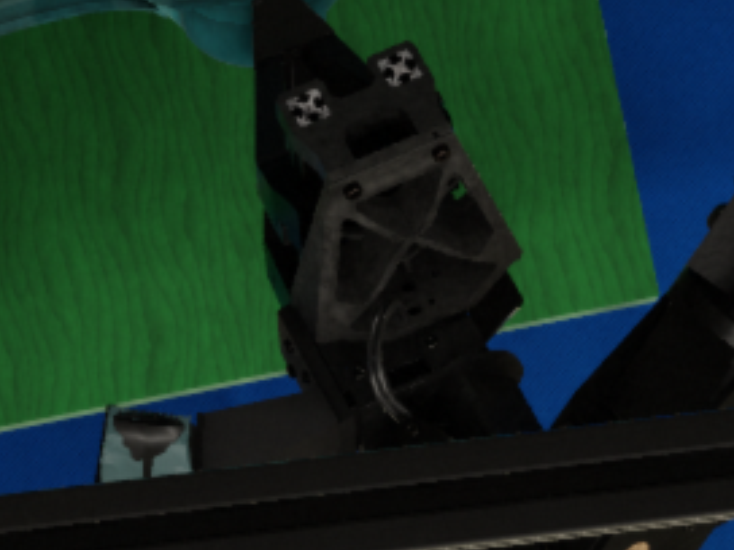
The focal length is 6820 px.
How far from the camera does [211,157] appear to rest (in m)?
2.238

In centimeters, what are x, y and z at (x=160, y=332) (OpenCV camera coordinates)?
(-6.8, 1.9, 223.3)

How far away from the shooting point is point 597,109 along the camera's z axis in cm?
224.1

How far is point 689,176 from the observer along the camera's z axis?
232.6 cm

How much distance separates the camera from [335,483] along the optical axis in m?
1.293

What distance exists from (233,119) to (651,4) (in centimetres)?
17.4

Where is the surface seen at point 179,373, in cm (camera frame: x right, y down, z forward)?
(-6.1, 3.2, 223.1)

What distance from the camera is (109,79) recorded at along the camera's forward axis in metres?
2.241

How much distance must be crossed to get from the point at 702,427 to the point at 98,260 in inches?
37.50

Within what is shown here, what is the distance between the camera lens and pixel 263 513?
1299 millimetres

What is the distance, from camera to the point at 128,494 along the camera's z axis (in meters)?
1.293

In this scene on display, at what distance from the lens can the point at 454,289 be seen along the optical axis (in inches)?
80.82

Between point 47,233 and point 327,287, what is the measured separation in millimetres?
223

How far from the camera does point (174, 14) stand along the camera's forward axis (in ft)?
6.966

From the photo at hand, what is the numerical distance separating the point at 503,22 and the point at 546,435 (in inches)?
37.63

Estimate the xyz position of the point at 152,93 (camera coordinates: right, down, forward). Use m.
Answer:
(-0.070, -0.060, 2.240)
